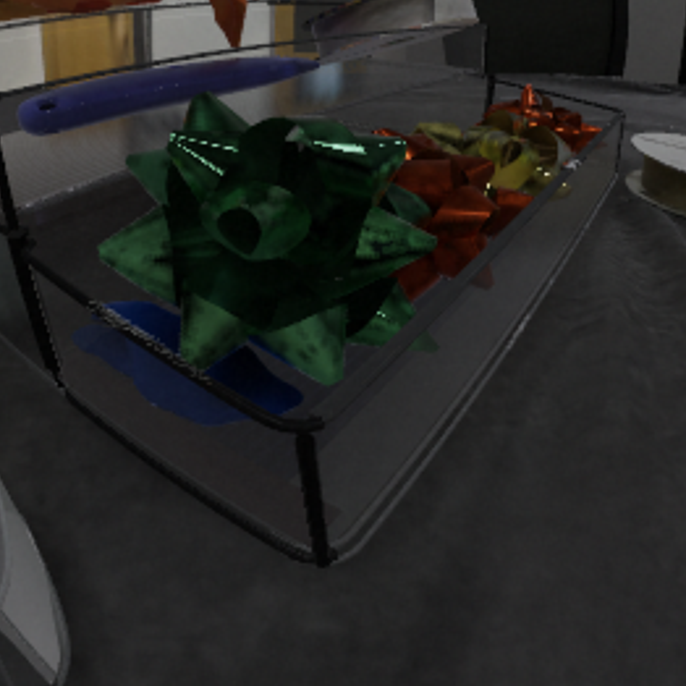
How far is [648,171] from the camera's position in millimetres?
229

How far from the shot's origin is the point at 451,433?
0.118m

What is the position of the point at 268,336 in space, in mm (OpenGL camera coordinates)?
(-12, 1, -92)

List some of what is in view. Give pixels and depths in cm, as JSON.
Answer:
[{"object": "green bow", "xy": [320, 257], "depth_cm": 11.3}]

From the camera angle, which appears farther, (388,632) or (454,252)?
(454,252)

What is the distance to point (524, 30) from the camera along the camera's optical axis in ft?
3.468

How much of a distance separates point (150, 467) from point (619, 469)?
90mm

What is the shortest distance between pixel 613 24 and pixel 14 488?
1336mm

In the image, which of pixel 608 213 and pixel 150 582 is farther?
pixel 608 213

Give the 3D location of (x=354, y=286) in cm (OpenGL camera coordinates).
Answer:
(0.2, 1.0, -10.2)

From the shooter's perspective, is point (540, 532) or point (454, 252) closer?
point (540, 532)

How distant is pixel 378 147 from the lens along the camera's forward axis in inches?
4.17

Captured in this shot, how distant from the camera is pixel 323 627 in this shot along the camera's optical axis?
0.080 meters

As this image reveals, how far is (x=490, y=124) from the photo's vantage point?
0.197 metres

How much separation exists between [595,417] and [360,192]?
0.067 metres

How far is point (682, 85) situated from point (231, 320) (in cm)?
65.0

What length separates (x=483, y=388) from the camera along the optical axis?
0.428 feet

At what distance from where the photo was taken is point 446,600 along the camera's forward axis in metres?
0.085
